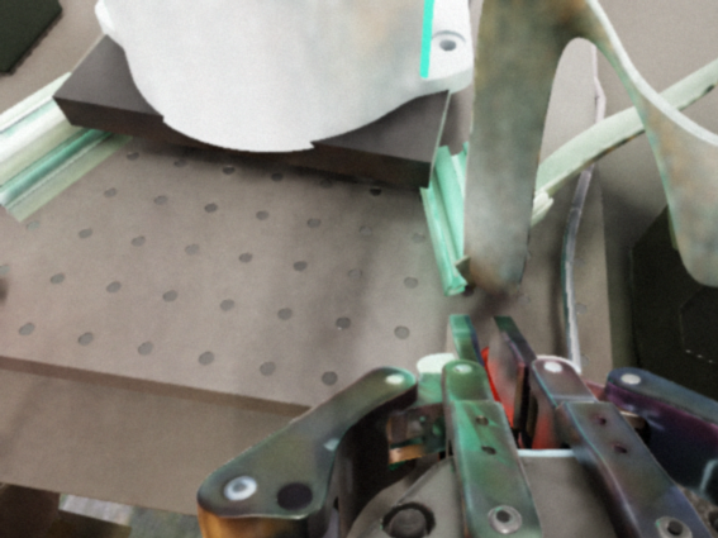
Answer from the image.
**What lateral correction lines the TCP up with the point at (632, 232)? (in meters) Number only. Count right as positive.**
+0.097

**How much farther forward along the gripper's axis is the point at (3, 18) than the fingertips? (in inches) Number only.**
7.0

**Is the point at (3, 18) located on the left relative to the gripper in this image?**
yes

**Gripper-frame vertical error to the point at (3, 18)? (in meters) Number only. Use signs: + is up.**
+0.131

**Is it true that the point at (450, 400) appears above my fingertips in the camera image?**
no

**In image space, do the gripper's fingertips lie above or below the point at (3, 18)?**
below

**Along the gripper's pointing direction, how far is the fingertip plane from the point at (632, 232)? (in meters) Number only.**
0.093

